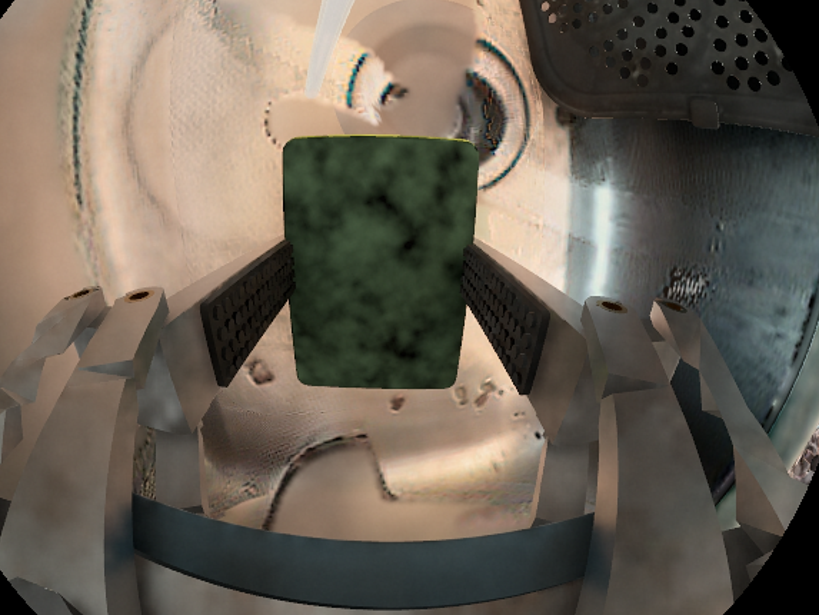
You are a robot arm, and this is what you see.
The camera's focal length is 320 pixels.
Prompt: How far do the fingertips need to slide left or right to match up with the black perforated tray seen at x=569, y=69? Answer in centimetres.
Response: right by 9.2 cm

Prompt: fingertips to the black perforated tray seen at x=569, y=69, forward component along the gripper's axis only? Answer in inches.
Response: 0.5 in

